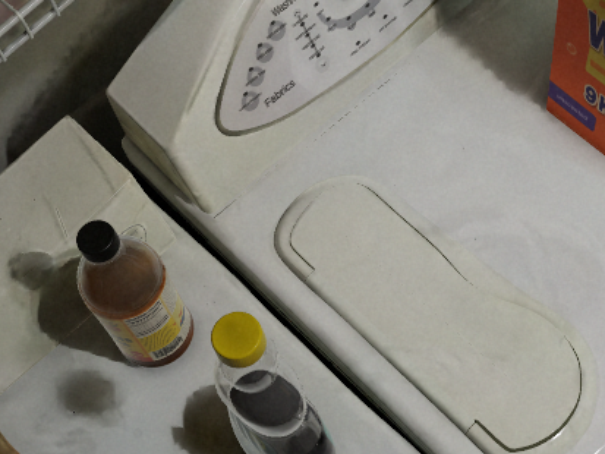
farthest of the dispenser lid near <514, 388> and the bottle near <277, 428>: the dispenser lid
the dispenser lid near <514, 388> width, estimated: 102 millimeters
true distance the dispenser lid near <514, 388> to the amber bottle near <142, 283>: 318 millimeters
